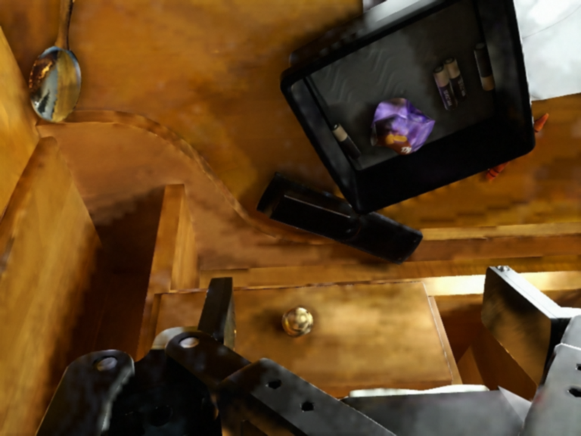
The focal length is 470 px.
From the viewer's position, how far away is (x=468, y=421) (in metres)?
0.088

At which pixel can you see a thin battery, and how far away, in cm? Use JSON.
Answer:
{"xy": [355, 155], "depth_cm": 45.1}

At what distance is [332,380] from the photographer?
1.014ft

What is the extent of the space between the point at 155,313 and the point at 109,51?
0.701 ft

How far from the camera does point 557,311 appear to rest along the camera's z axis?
128mm

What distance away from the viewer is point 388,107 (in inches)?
16.21

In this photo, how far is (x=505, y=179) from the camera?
511 millimetres

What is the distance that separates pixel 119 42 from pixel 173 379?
339 millimetres

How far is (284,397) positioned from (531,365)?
0.278 ft

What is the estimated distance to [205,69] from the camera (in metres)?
0.396

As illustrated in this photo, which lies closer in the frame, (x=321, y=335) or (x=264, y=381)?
(x=264, y=381)

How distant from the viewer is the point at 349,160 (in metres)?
0.467

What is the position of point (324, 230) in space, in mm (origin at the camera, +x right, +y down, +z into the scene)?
(36, 13, 501)

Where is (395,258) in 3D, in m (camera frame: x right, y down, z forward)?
(0.122, 0.047, 0.546)

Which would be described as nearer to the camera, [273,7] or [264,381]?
[264,381]

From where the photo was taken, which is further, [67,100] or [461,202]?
[461,202]

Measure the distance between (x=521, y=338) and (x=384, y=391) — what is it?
62 millimetres

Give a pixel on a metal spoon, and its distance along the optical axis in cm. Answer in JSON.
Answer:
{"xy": [54, 88], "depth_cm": 39.1}

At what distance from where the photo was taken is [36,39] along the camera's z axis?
0.369 m
